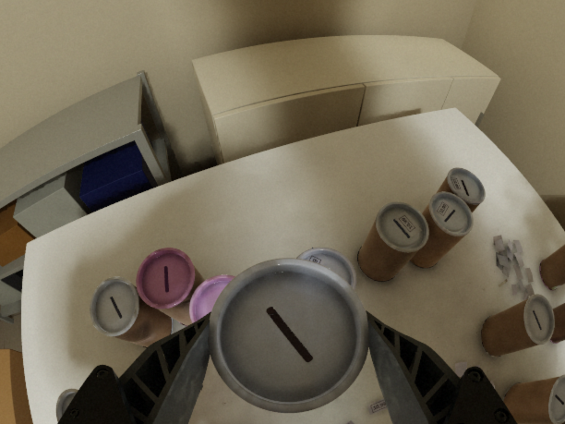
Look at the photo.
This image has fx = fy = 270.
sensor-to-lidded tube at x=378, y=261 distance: 331 mm.
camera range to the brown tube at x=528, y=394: 196 mm.
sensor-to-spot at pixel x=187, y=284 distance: 270 mm.
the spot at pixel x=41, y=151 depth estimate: 609 mm.
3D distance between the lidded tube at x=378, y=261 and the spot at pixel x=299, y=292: 239 mm.
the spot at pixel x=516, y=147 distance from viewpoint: 1203 mm.
